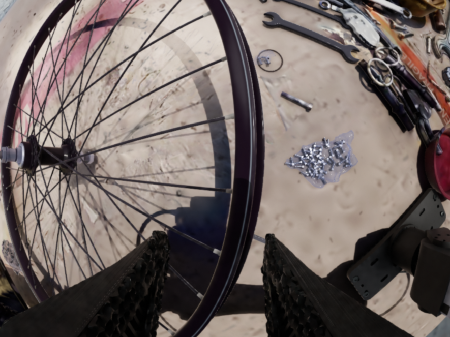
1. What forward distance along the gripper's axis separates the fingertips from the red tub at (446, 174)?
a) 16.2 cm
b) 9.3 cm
a) 16.2 cm
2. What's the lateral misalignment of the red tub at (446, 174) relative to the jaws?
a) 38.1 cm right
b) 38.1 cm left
a) 38.1 cm right
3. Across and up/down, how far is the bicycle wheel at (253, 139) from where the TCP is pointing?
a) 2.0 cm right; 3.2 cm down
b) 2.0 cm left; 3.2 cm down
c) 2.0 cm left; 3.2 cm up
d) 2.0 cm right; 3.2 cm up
d) 2.0 cm right; 3.2 cm up
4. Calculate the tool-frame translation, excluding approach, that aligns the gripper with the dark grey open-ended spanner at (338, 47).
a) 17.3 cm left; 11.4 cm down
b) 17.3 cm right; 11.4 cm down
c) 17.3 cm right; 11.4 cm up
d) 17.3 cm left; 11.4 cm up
c) 17.3 cm right; 11.4 cm up
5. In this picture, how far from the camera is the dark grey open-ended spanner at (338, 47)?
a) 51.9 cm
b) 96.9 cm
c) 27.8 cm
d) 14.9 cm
c) 27.8 cm
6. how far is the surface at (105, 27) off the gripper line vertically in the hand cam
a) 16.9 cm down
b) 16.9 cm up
b) 16.9 cm up
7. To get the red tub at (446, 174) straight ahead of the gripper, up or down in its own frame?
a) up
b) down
b) down
